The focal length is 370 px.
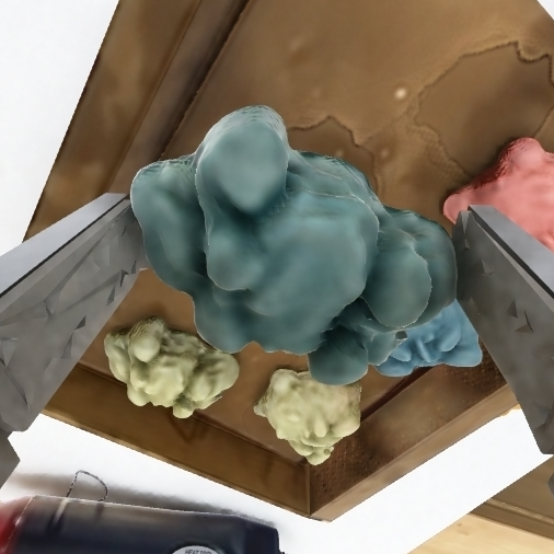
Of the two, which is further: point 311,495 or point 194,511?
point 194,511

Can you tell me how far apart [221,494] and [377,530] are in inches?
5.59

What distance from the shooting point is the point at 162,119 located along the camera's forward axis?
0.381 feet

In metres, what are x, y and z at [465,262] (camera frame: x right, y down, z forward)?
(0.033, -0.003, 0.062)

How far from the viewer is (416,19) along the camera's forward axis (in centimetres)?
10.0

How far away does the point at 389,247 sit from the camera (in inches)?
2.14

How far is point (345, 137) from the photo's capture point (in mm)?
120

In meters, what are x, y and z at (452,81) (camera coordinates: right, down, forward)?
(0.055, -0.061, 0.108)

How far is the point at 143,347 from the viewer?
0.155 metres

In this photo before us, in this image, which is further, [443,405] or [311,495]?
[311,495]

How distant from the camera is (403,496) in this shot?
30.0 cm

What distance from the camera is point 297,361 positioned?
0.179 meters

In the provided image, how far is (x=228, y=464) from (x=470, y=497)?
0.723 ft

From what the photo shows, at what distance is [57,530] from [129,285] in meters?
0.289

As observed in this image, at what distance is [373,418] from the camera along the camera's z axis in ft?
0.653

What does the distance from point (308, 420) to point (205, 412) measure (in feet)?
0.202

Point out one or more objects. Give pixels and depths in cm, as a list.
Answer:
- teal bear (333, 253): 4.9 cm
- black heat gun (66, 544): 26.9 cm
- green bear (174, 359): 16.0 cm
